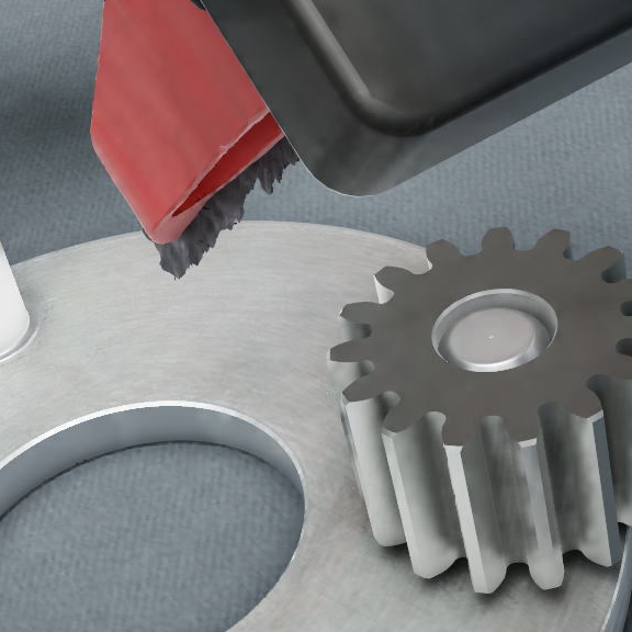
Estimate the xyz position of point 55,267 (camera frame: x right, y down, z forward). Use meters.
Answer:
(-0.042, -0.008, 0.310)

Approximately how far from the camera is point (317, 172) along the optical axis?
127 mm

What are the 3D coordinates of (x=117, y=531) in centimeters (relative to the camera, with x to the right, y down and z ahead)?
(-2.8, 3.1, 27.2)

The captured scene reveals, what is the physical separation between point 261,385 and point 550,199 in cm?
6.5

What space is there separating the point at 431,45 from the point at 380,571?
134 mm

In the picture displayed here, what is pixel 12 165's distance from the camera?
1.151 ft

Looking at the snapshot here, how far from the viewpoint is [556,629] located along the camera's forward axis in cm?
23.2

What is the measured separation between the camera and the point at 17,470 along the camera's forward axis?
278 mm

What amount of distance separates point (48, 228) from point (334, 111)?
0.715ft

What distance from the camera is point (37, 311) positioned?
0.302 m

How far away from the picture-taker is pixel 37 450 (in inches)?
10.97

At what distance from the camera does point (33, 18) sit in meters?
0.392

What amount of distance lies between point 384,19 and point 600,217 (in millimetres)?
191

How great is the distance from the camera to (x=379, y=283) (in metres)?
0.247

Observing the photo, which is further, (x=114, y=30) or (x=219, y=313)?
(x=219, y=313)

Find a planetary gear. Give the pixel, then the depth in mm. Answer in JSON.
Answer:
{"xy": [593, 392], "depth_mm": 223}

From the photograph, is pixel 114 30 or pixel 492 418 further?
pixel 492 418

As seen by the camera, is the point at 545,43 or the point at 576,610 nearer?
the point at 545,43
